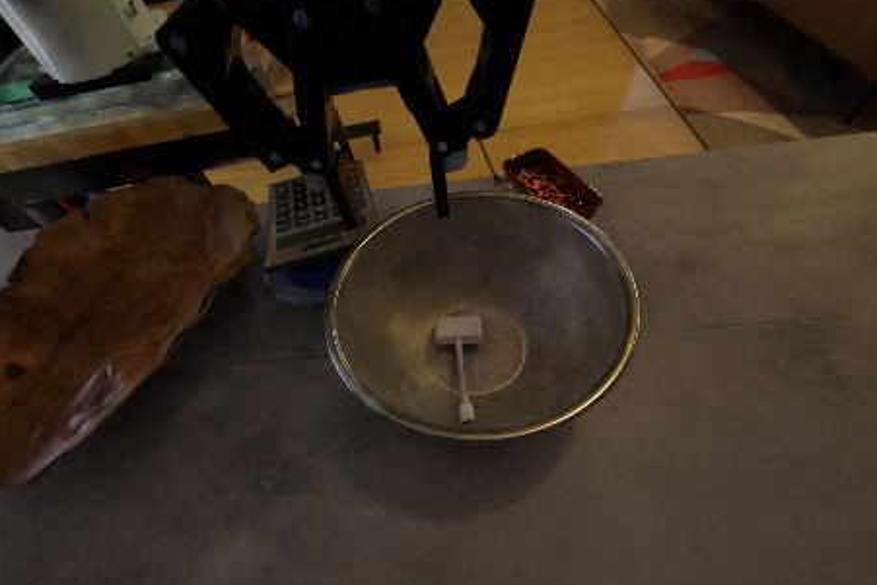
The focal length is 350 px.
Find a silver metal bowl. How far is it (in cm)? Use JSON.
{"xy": [547, 379], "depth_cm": 25.8}
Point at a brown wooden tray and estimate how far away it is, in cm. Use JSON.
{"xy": [148, 282], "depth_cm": 36.6}
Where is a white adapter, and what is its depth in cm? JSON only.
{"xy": [452, 329], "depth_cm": 28.6}
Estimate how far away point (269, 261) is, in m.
0.290
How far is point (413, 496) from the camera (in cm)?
24.1
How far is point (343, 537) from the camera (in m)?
0.234
